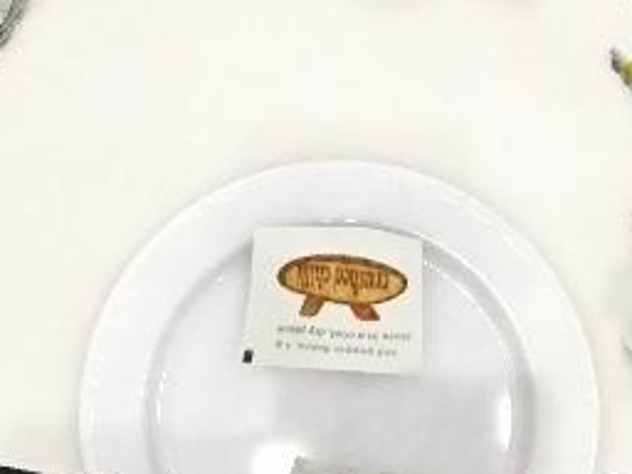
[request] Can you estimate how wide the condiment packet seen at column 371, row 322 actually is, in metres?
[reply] about 0.061 metres
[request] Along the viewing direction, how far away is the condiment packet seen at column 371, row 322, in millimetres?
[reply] about 168 millimetres
